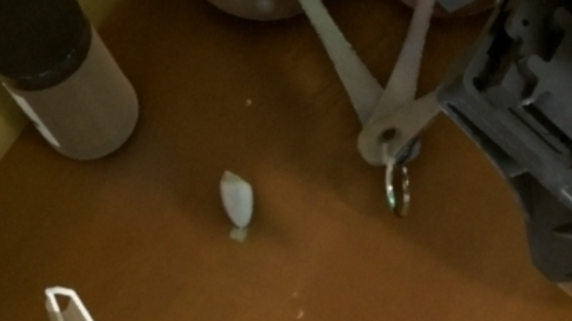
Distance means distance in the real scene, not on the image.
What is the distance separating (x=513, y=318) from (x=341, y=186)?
0.309 ft

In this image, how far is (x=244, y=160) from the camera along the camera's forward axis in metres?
0.90

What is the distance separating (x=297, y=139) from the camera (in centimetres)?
89.6

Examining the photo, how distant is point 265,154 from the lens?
89.6 centimetres

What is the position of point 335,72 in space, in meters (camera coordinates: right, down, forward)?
(0.021, -0.038, 0.904)

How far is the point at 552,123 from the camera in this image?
64.2 cm

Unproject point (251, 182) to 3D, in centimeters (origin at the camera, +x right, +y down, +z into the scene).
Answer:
(-1.4, 0.9, 89.2)

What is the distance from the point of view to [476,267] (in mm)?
857

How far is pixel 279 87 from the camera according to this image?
90.7cm

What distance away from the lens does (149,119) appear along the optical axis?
914 millimetres

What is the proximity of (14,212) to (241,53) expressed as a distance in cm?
11.9

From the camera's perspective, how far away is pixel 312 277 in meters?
0.87
